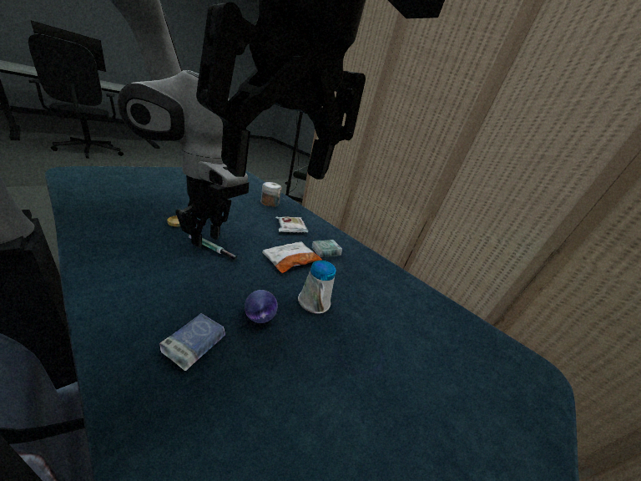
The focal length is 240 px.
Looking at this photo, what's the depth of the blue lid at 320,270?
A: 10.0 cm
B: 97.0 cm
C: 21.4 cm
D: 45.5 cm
D: 45.5 cm
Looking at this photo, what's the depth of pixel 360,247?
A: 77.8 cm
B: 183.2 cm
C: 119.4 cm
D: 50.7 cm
A: 77.8 cm
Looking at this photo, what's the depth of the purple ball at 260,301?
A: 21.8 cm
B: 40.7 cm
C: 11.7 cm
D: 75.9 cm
B: 40.7 cm
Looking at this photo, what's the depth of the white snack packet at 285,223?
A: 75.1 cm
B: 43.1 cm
A: 75.1 cm
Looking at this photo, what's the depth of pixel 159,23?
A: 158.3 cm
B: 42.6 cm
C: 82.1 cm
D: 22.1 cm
B: 42.6 cm
